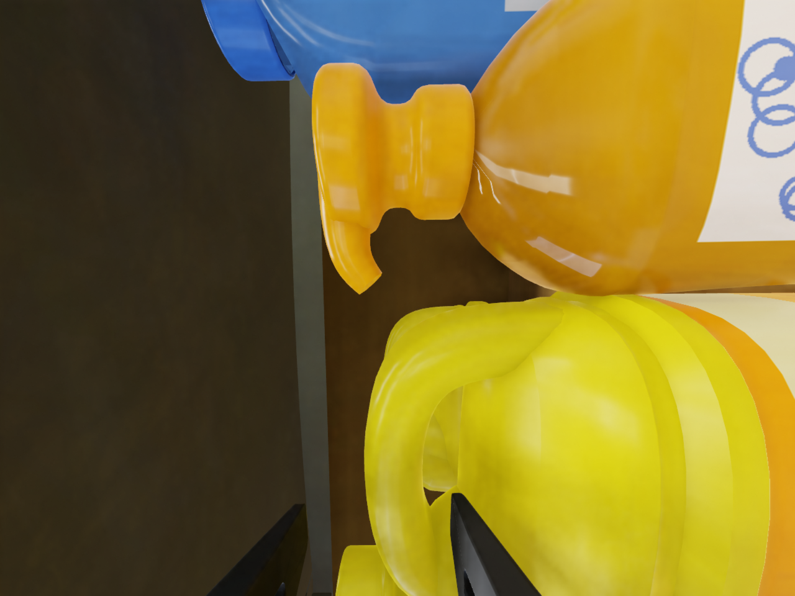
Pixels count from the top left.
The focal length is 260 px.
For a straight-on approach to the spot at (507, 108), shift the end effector 3.3 centimetres to the right and 11.0 centimetres up.
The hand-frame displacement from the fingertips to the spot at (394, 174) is 0.5 centimetres to the right, 9.6 centimetres up and 1.3 centimetres forward.
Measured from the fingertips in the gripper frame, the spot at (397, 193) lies 0.5 centimetres to the right, 9.2 centimetres up and 1.7 centimetres forward.
